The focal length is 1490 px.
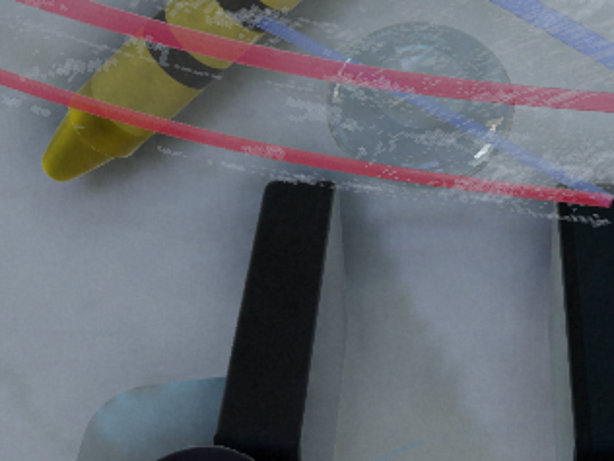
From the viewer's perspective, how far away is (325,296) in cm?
14.0

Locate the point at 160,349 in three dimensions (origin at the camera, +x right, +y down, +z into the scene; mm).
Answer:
(-16, 13, 172)

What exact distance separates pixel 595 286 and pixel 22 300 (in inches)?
2.66

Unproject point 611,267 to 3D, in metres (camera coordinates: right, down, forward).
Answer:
(0.028, 0.003, 0.135)

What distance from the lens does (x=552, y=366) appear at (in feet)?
0.496

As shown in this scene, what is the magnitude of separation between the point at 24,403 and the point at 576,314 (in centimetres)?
7.6

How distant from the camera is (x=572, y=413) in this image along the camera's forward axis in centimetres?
12.2

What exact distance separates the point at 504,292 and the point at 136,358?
1.69 inches

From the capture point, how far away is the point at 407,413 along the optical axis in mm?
175

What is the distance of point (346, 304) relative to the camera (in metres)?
0.165

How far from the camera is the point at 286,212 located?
0.476ft

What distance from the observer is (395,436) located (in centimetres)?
17.8

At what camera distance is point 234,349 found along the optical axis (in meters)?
0.131

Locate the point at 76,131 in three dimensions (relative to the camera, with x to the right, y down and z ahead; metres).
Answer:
(-0.022, -0.009, 0.146)

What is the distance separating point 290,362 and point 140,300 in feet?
0.140

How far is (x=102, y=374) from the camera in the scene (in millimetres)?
175
